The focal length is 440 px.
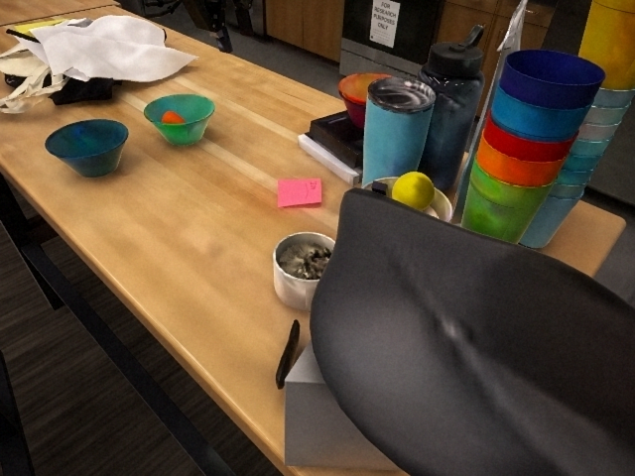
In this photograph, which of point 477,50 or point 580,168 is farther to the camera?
point 477,50

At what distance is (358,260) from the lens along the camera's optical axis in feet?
1.12

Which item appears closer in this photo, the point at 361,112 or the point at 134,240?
the point at 134,240

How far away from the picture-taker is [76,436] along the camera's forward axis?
54.43 inches

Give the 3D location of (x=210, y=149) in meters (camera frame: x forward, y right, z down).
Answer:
(0.773, -0.189, -0.157)

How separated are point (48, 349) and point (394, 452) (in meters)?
1.74

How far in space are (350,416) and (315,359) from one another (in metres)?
0.05

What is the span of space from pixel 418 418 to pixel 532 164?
0.30m

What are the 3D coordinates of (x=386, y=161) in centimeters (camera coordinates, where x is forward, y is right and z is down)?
(57.1, 9.0, -10.0)

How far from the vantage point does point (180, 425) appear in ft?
3.50

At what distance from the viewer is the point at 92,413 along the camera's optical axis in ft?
4.73

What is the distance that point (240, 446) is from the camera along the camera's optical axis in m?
1.38

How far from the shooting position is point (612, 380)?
0.25m

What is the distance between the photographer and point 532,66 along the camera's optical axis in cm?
45.4

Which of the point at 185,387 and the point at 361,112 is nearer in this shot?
the point at 361,112

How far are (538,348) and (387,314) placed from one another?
0.09 meters

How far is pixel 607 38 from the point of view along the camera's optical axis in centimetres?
42.1
